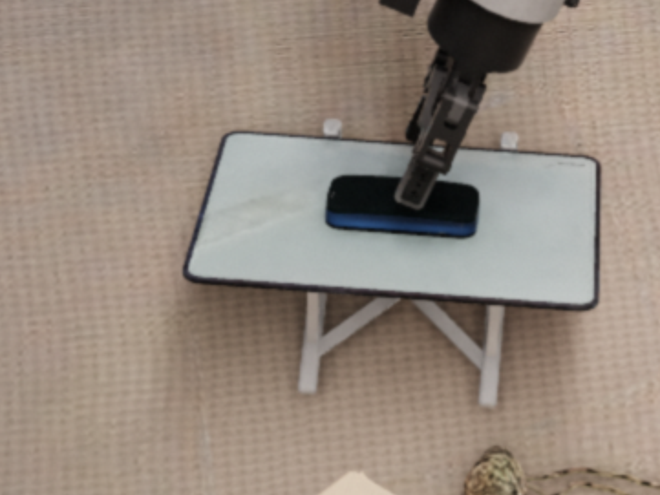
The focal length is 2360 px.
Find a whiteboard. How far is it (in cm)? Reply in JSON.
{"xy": [540, 210], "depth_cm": 177.2}
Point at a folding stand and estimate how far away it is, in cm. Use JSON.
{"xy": [309, 379], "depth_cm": 181.2}
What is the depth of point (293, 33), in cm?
191.6
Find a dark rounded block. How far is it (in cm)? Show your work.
Location: (375, 210)
Edges: (325, 200), (478, 211)
Size in the image = √((478 − 325)² + (211 − 200)²) = 153 px
Actual size ≈ 11.3 cm
Depth = focal length × actual size / size in the image = 2360 × 11.3 / 153 = 174.3 cm
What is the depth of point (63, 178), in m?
1.872
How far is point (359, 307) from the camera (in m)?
1.842
